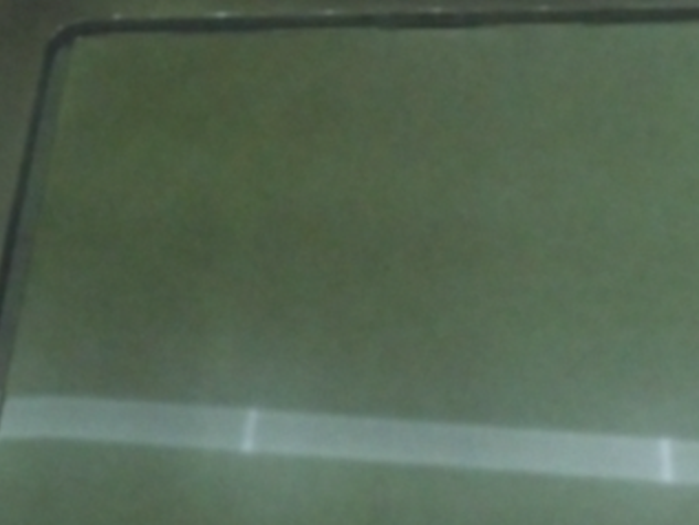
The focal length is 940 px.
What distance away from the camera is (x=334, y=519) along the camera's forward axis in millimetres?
111

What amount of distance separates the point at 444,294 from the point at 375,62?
0.044 metres

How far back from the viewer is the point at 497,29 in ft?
0.510

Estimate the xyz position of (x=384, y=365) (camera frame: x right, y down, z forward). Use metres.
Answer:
(0.005, 0.013, 0.122)

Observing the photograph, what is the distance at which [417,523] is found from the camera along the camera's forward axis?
0.110 m

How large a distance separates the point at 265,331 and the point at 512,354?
0.033m

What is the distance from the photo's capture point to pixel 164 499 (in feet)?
0.370

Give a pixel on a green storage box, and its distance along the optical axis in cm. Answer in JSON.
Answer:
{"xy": [472, 265], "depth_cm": 13.0}

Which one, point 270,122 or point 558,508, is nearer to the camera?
point 558,508

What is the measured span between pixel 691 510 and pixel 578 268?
36 millimetres

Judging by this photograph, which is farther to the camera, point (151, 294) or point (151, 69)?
point (151, 69)

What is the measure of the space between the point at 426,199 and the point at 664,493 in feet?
0.172

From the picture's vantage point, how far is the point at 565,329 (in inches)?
4.89

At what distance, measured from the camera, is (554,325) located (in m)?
0.125

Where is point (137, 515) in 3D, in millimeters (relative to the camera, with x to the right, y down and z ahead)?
(-25, 30, 112)

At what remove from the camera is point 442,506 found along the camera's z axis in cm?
11.1

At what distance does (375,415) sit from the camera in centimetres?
11.8

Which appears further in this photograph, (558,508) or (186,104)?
(186,104)
